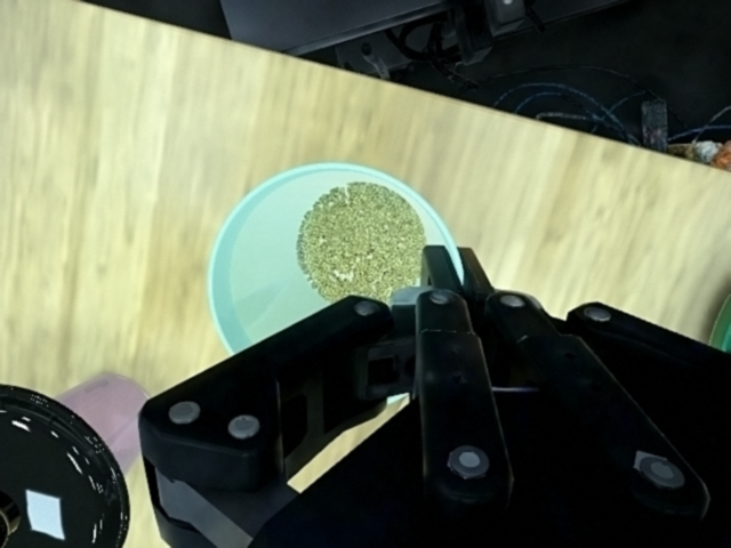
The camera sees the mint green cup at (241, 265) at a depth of 18 cm.
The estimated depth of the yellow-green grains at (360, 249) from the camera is 23 cm.
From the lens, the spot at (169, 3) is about 105 cm away.
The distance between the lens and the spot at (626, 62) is 99 cm.
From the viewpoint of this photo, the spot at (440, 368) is 9 cm away.
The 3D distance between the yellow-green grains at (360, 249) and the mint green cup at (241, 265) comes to 7 cm.
